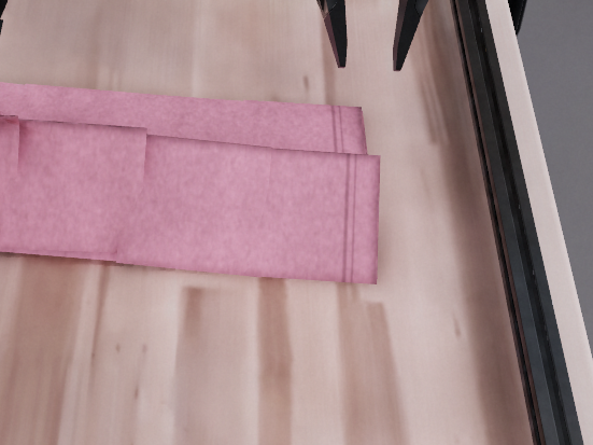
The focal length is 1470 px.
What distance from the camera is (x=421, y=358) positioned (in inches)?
31.92

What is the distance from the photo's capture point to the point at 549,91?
240.7 cm

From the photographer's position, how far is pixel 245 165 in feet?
2.800

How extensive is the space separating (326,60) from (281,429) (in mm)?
327

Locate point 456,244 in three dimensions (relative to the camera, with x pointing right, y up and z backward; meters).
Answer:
(0.095, -0.013, -0.882)

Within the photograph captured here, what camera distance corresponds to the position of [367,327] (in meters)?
0.824

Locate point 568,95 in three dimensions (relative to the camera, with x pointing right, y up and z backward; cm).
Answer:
(43.9, 20.6, -240.4)

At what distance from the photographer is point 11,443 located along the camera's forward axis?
0.738 metres

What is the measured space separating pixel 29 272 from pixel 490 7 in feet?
1.396

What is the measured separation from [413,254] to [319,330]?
87 mm

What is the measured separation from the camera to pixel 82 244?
0.837 metres

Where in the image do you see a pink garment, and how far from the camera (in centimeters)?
(292,206), 85.3 centimeters

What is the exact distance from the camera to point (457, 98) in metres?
0.989

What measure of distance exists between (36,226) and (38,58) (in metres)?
0.182

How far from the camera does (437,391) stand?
2.605 feet
